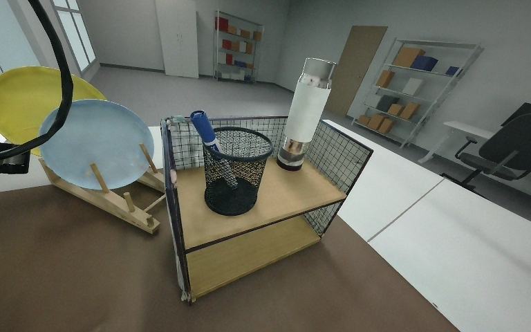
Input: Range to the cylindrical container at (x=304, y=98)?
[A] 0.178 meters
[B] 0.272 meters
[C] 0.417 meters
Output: B
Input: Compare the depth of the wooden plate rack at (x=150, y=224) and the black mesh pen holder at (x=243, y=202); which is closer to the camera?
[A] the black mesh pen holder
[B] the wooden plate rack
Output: A
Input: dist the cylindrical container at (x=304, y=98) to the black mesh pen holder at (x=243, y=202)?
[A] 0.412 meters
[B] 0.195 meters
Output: B
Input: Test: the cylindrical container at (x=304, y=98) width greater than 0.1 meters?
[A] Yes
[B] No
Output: B
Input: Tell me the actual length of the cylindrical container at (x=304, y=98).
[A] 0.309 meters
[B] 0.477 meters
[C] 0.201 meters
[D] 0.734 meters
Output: C
